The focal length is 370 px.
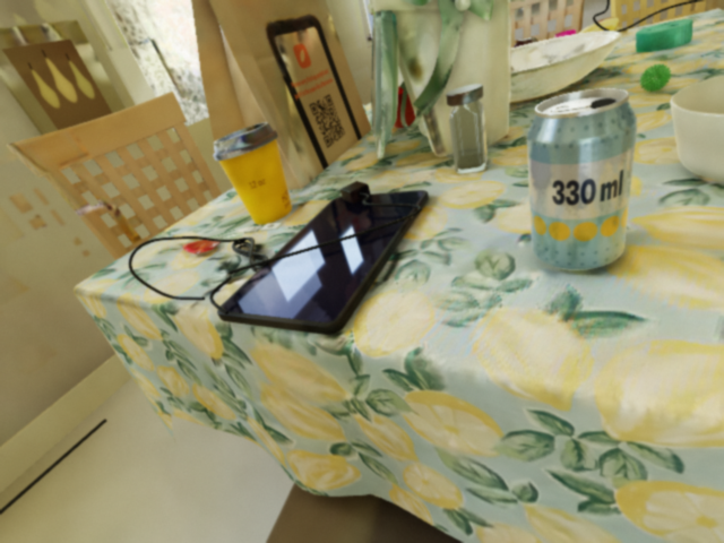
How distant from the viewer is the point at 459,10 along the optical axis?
1.547ft

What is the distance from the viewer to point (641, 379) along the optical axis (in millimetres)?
208

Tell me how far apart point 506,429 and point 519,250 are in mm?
157

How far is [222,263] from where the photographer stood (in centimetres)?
49.0

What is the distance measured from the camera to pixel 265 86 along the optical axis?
60.2 cm

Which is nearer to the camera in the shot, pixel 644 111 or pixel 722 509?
pixel 722 509

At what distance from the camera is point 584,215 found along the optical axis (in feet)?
0.86

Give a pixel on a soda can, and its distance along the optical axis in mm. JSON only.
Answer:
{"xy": [600, 123], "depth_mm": 231}

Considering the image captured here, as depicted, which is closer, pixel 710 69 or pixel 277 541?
pixel 277 541

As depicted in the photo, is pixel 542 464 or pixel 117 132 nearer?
pixel 542 464

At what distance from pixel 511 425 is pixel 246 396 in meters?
0.31

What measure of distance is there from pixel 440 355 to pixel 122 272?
1.684ft

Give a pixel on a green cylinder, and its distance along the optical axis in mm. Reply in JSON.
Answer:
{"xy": [674, 34], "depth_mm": 764}

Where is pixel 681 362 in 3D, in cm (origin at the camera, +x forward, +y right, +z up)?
(21.0, 17.9, -5.1)

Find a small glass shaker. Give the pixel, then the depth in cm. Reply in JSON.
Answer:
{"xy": [467, 122], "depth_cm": 47.9}

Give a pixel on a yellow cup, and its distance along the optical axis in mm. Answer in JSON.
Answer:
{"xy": [265, 184], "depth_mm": 529}

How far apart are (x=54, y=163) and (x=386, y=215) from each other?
93.9 centimetres

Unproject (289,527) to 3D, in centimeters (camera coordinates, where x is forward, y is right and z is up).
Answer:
(49.0, -9.6, -33.6)

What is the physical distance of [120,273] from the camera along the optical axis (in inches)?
21.98

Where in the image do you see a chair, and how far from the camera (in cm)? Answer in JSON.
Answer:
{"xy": [154, 120], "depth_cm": 108.0}

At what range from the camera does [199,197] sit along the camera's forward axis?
116.0 cm

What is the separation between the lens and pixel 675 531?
0.786ft

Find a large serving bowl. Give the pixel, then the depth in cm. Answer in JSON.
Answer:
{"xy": [542, 59], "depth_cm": 87.7}
